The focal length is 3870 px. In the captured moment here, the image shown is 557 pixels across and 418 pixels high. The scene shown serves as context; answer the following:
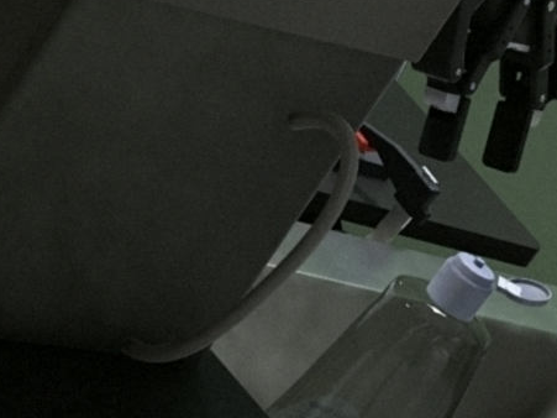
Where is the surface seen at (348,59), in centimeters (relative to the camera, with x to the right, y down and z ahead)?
(3.4, -7.2, 187.7)

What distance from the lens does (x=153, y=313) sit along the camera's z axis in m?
1.92

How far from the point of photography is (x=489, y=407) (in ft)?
9.77

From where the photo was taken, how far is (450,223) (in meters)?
2.99

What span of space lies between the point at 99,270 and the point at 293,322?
3.006 ft

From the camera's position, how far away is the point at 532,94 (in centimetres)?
216.5

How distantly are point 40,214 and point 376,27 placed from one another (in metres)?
0.19

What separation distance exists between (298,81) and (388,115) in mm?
1266

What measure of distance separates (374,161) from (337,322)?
0.679 ft

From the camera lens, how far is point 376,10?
1.86 m

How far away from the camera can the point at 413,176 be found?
2.91m

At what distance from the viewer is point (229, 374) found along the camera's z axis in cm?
199.3

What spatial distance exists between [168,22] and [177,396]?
238 mm

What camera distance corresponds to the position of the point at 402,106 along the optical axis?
124.66 inches

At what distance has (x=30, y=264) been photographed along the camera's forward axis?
182.6cm

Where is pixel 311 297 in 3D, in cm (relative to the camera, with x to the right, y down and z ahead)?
(2.4, 6.3, 276.5)

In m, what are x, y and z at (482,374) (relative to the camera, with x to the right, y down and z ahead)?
(0.155, 0.126, 2.941)

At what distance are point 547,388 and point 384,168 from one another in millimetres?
215
